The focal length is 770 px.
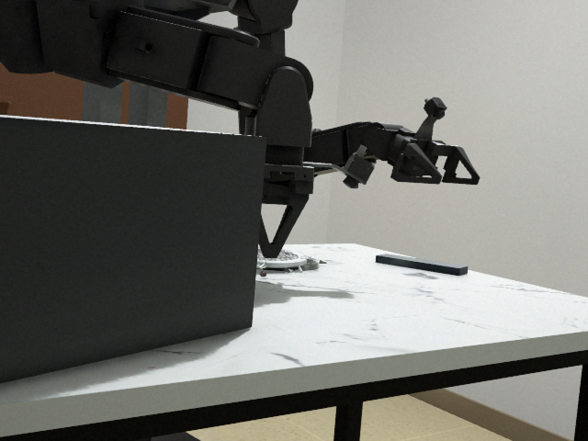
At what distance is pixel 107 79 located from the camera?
2.750 feet

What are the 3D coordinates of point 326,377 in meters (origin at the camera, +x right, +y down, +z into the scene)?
(0.023, 0.109, 0.539)

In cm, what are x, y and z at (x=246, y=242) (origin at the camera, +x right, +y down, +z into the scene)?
(-3.7, 1.7, 60.4)

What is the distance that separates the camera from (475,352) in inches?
24.61

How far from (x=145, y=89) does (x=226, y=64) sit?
678 mm

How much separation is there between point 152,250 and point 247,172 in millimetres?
108

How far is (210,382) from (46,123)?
0.611 feet

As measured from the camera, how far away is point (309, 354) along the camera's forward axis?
1.833ft

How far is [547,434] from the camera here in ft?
8.237

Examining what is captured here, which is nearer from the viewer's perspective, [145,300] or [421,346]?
[145,300]

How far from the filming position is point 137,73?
808 mm

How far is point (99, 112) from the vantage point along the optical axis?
4.438 ft

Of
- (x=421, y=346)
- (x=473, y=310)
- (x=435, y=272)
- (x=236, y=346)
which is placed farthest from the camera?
(x=435, y=272)

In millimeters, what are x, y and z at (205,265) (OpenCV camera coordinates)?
(-65, 34, 570)

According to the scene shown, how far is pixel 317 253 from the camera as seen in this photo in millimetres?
1098

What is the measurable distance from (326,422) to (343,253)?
168.0 centimetres

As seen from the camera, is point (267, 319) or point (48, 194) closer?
point (48, 194)

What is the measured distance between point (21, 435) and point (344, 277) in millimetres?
495

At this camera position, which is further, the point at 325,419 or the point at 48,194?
the point at 325,419

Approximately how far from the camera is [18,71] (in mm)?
869

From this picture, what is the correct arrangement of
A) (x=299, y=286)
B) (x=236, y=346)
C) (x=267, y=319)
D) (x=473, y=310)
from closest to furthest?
(x=236, y=346), (x=267, y=319), (x=473, y=310), (x=299, y=286)

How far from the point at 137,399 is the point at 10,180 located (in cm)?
14.6

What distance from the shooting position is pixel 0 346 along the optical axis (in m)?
0.440
